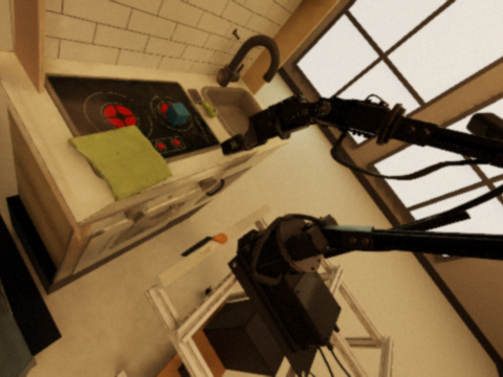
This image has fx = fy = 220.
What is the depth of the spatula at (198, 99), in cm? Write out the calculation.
True size ~ 9.4 cm
Endpoints: (188, 89), (215, 116)
Apparent size = sqrt((215 - 188)**2 + (116 - 89)**2) = 38 px
Depth = focal length * true size / apparent size = 220 * 9.4 / 38 = 54.4 cm
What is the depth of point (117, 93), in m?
0.398
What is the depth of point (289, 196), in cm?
189.3
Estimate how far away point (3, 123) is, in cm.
89.2
